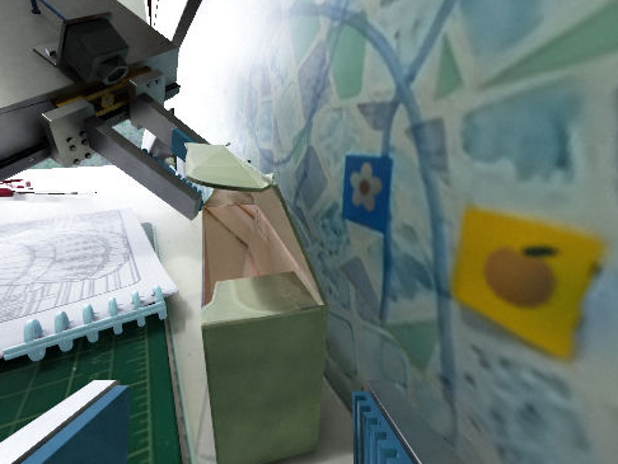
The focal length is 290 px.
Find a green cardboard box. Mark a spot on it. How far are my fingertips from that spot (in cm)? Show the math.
Where the fingertips would meet: at (240, 435), depth ≈ 6.2 cm
Green cardboard box: at (240, 248), depth ≈ 16.1 cm
Forward = object depth - fingertip depth = 16.1 - 6.2 = 9.9 cm
Right of the fingertips ≈ -1.3 cm
Down from the fingertips ≈ -3.4 cm
Total distance = √(forward² + right² + down²) = √(9.9² + (-1.3)² + (-3.4)²) = 10.5 cm
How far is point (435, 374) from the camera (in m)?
0.07
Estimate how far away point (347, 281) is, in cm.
10.4
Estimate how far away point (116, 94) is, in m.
0.19
